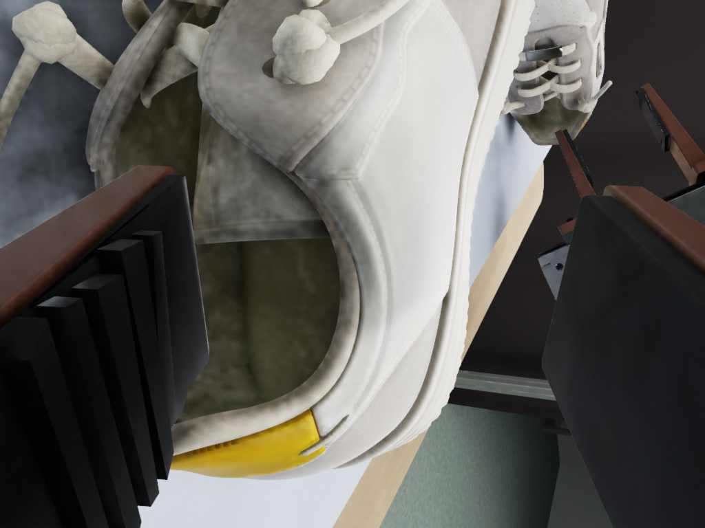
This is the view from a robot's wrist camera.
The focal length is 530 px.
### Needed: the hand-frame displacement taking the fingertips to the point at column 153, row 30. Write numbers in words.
Left by four centimetres, then up by three centimetres, then forward by three centimetres.

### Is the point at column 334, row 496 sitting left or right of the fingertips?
Left.

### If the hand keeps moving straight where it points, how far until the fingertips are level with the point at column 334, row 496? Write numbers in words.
Seven centimetres.

